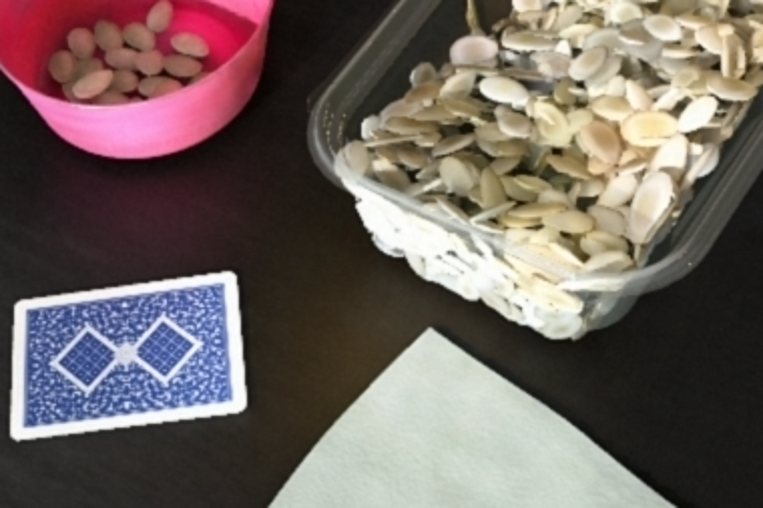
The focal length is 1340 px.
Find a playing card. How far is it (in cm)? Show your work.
Pixel: (129, 376)
Opposite edges: (12, 370), (240, 341)
Span in the image = √((240 - 12)² + (370 - 341)²) = 230 px
Physical span ≈ 8.8 cm
Depth = focal length × physical span / span in the image = 1340 × 8.8 / 230 = 51.3 cm
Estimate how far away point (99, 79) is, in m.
0.573
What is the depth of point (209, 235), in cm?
53.2
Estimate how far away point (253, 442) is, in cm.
47.9
